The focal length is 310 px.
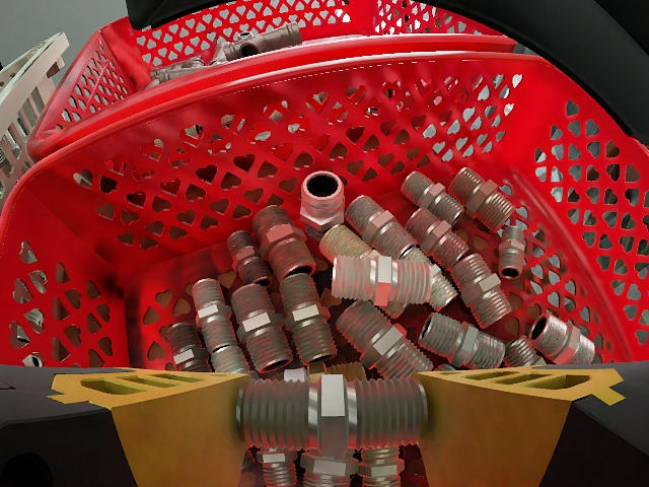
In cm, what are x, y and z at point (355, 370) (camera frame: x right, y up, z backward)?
(1.3, -5.4, -12.4)

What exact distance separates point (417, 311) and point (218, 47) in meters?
0.33

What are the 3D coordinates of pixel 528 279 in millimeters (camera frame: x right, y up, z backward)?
(128, -23, -166)

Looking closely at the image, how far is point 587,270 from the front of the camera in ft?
0.54

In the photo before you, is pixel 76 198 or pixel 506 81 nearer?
pixel 76 198

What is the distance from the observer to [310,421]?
0.06 meters

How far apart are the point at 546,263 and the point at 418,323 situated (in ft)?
0.34

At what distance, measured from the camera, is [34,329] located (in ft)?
0.40

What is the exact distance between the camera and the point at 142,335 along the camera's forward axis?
15.1 centimetres

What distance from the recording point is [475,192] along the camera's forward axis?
17.5cm

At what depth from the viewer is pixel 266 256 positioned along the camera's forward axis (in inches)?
6.35

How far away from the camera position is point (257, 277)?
0.15m

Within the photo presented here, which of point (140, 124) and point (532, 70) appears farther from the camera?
point (532, 70)

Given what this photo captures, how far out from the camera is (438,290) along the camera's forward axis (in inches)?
5.81

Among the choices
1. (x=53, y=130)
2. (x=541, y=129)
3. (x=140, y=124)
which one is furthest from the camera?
(x=541, y=129)

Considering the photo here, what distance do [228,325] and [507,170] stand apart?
22.5 cm

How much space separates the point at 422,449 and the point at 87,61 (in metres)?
0.34

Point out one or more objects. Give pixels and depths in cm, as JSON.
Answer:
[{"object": "straight fitting", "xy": [296, 405], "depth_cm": 6.5}, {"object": "red basket", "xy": [38, 216], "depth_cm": 10.5}]
